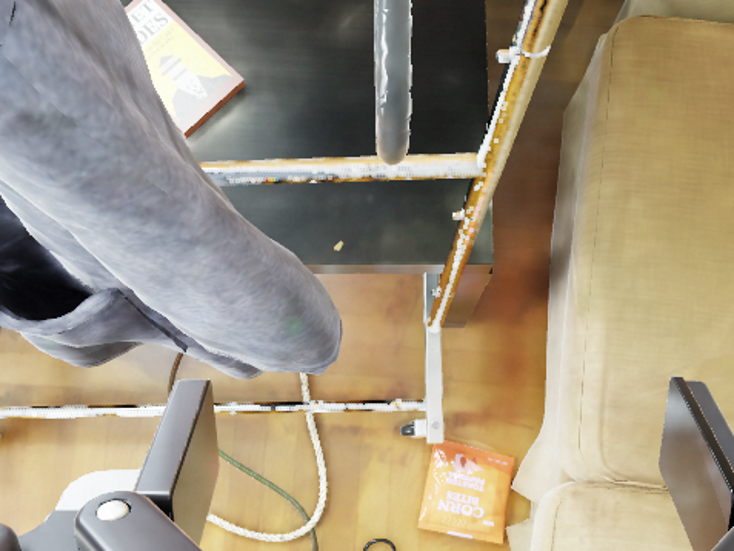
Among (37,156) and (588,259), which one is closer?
(37,156)

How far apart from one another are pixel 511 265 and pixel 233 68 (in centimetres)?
64.3

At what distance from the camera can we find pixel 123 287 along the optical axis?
0.626 metres

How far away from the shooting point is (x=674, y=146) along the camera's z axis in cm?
126.0

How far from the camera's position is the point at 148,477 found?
0.513ft

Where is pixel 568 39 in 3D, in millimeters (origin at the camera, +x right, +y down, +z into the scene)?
(373, -437, 1797)

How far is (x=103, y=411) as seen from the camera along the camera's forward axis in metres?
1.541

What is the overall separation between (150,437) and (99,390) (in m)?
0.119

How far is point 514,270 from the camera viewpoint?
66.78 inches

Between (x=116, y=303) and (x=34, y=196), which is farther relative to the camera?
(x=116, y=303)

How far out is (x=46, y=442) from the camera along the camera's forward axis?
163.0 cm

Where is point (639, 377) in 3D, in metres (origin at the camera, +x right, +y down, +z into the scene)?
(0.335, 0.126, 1.192)

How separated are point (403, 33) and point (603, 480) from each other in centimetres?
107.2

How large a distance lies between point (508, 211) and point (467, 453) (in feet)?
1.413

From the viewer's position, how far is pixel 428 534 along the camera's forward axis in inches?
62.76

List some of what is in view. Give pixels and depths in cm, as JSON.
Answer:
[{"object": "clothes rack", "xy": [511, 97], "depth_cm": 65.8}, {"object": "orange snack packet", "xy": [453, 480], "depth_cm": 158.5}]

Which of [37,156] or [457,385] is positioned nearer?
[37,156]

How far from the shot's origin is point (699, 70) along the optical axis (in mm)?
1289
